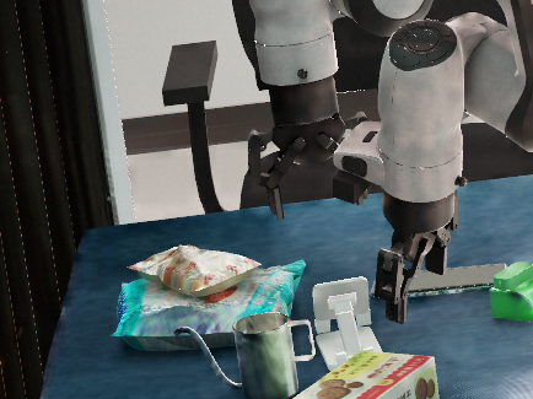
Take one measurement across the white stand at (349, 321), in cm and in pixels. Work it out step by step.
Actual size ≈ 6.5 cm
Endpoints: (315, 329), (370, 317)
Apparent size = √((370 - 315)² + (329 - 317)²) = 56 px
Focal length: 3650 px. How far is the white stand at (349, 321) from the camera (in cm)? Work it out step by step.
Distance from the camera = focal length · actual size / apparent size = 3650 · 6.5 / 56 = 423.7 cm
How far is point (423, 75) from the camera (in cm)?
366.0
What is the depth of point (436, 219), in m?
3.786
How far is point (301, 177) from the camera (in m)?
5.804
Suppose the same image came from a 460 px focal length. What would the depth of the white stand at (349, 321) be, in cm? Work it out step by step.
Distance from the camera = focal length · actual size / apparent size = 460 · 6.5 / 56 = 53.4 cm
